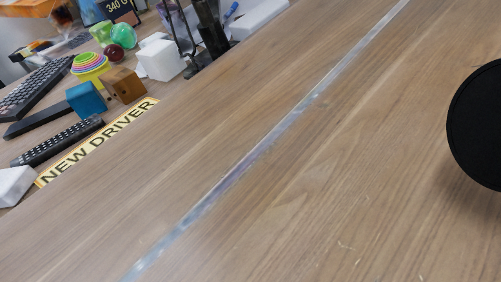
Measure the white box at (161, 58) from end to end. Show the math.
Physical size ≈ 9.2 cm
Opposite edges: (151, 42), (173, 77)
Size in pixels = √((173 - 151)² + (77 - 42)²) = 41 px
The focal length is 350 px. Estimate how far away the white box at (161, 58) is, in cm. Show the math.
Distance from the camera = focal length · physical size / size in pixels = 350 · 9.2 / 41 = 78.5 cm
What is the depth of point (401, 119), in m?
0.425
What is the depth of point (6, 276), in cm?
39.9
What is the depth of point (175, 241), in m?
0.375
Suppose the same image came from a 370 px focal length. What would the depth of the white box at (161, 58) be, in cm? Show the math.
Distance from the camera = focal length · physical size / size in pixels = 370 · 9.2 / 41 = 83.0 cm
